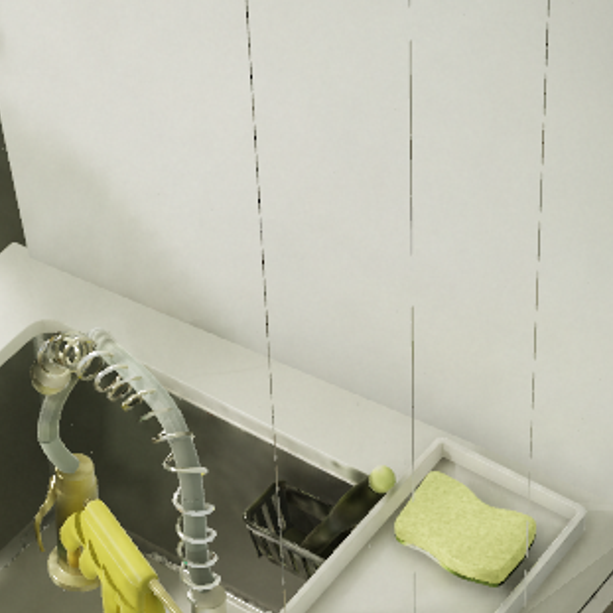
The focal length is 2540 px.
Q: is the camera less than 300 centimetres away from the yellow glove seen at (x=105, y=537)
A: Yes.
Q: Estimate how far from the lens the point at (x=207, y=450) is. In cm, please. No need to be exact. Write numbers in words.
A: Two hundred twenty-one centimetres.
Q: The yellow sponge seen at (x=426, y=521) nearer to the lens than the faucet hose seen at (x=105, y=343)?
A: No.
Q: Depth estimate for the point at (x=28, y=399), please. In cm, please. No need to be exact. Write numbers in words.
A: Two hundred thirty centimetres.
Q: In terms of distance to the camera, which is greater: the point at (x=204, y=24) or the point at (x=75, y=448)?
A: The point at (x=75, y=448).
Q: what depth is the point at (x=440, y=62) at
In cm, please. No need to be exact. Write numbers in words.
A: One hundred eighty-four centimetres.
Q: What's the depth of the point at (x=405, y=450) in this frame? In cm, please. No need to be exact. Write numbers in words.
A: Two hundred eleven centimetres.
